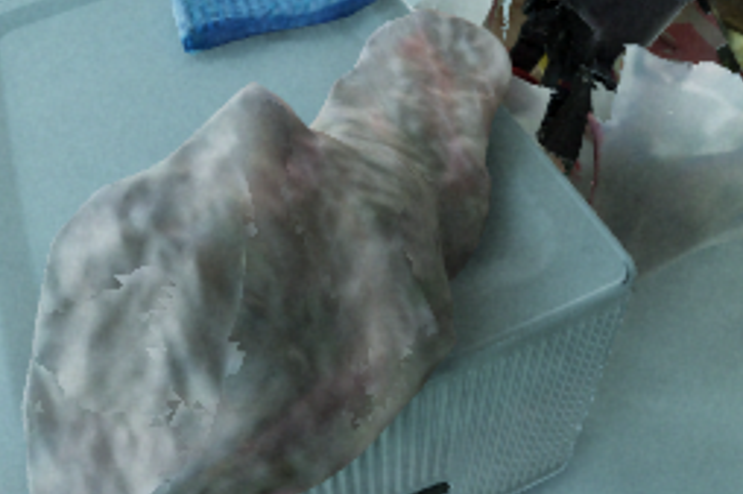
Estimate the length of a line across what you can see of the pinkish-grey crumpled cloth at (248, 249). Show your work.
True size ≈ 11.1 cm
Opposite edges: (178, 149), (378, 435)
Size in the image = sqrt((378 - 178)^2 + (435 - 149)^2) = 349 px
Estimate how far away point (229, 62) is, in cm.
38.1
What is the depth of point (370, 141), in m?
0.267
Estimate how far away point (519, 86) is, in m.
0.359
